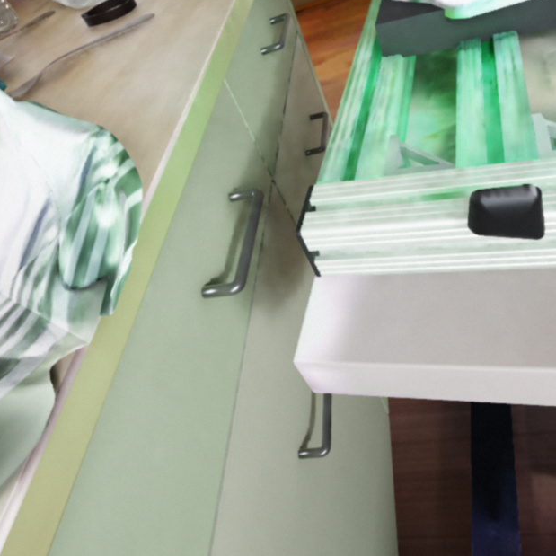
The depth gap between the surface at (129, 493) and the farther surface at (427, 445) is 76.9 cm.
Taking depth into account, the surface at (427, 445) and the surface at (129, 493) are 89.1 cm apart.
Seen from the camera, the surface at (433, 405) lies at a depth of 107.7 cm.
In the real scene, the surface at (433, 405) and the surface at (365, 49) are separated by 90.1 cm, point to point.
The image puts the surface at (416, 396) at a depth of 23.9 cm.
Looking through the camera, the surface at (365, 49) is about 34.3 cm away.
